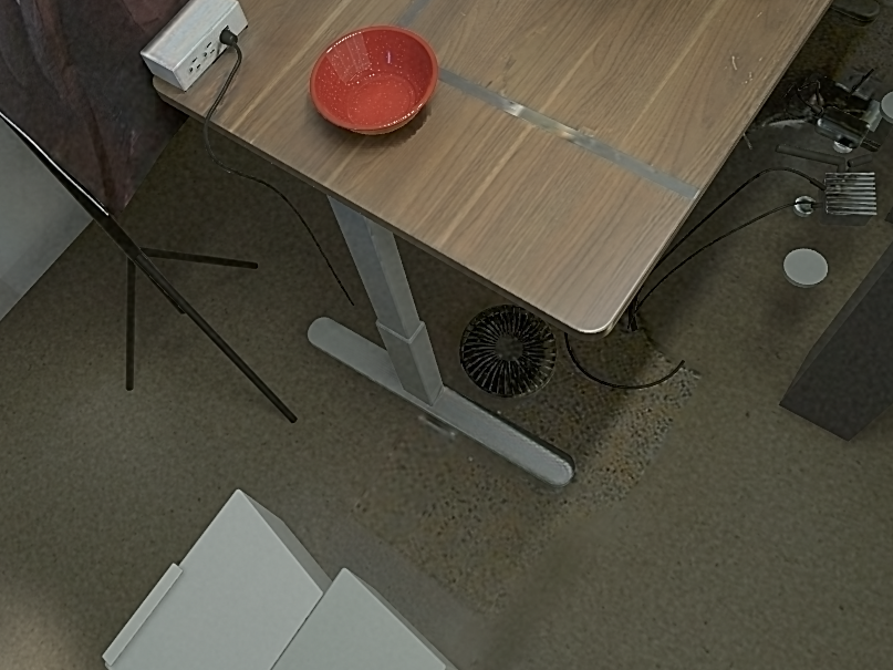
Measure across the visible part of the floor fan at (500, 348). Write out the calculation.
Actual span ≈ 20.7 cm
Opposite edges: (464, 328), (550, 377)
Span in the image = √((550 − 464)² + (377 − 328)²) = 99 px
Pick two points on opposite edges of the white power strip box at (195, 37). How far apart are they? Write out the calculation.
Actual span ≈ 8.2 cm
Opposite edges: (173, 17), (217, 58)
Span in the image = √((217 − 173)² + (58 − 17)²) = 60 px
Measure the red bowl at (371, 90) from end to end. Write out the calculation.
Actual span ≈ 16.5 cm
Opposite edges: (330, 122), (417, 35)
Span in the image = √((417 − 330)² + (122 − 35)²) = 123 px
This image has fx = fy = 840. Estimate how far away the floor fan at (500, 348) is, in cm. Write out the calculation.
Distance = focal length × actual span / span in the image = 840 × 20.7 / 99 = 175.6 cm
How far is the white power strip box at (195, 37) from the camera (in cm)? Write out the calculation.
Distance = focal length × actual span / span in the image = 840 × 8.2 / 60 = 114.8 cm
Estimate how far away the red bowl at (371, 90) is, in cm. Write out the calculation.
Distance = focal length × actual span / span in the image = 840 × 16.5 / 123 = 112.7 cm
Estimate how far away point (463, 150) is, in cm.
106.4
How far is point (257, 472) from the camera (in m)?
1.851
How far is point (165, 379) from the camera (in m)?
1.988
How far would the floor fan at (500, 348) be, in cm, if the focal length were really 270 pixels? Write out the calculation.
Distance = focal length × actual span / span in the image = 270 × 20.7 / 99 = 56.5 cm
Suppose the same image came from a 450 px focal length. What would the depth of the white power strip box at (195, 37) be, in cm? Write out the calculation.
Distance = focal length × actual span / span in the image = 450 × 8.2 / 60 = 61.5 cm
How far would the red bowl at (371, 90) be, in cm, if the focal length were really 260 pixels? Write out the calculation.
Distance = focal length × actual span / span in the image = 260 × 16.5 / 123 = 34.9 cm
